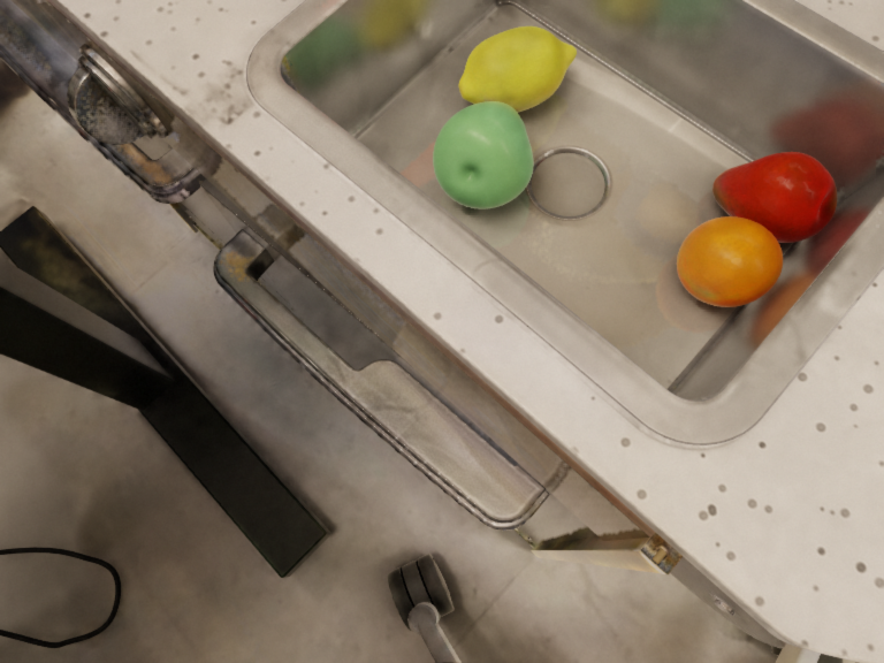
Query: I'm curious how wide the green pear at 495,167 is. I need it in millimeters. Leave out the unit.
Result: 46
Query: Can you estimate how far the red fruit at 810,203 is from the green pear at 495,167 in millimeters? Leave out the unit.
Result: 135
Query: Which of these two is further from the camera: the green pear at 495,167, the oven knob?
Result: oven knob
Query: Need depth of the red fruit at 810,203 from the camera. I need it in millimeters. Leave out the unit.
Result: 277
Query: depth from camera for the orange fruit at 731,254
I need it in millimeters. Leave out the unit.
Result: 274
